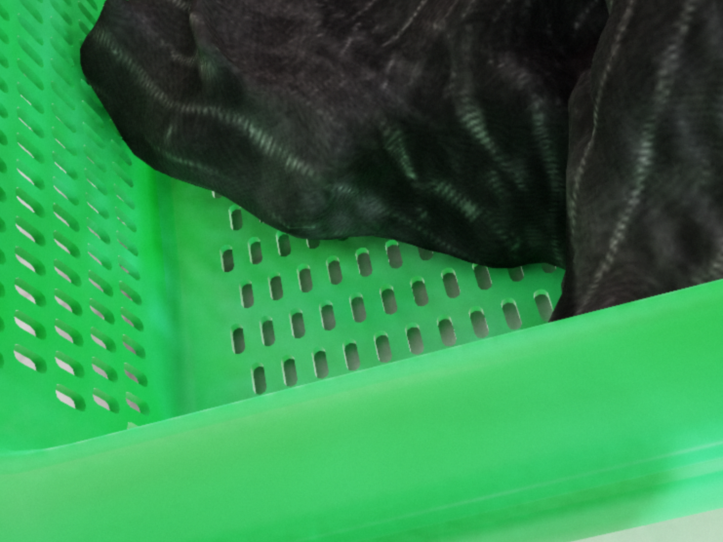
Determine whether pixel (461, 368) or pixel (600, 213) is closer to the camera.
pixel (461, 368)
What is the Euclidean distance between pixel (414, 376) and pixel (276, 407)?
approx. 0.016 meters
From the viewpoint of this shot, is pixel (349, 204) under 0.56 meters away? True or false?
true
Give me the range from the camera to pixel (414, 376).
approx. 0.115 meters
is pixel (615, 121) more distant from the lens than pixel (276, 407)
True or false?
true
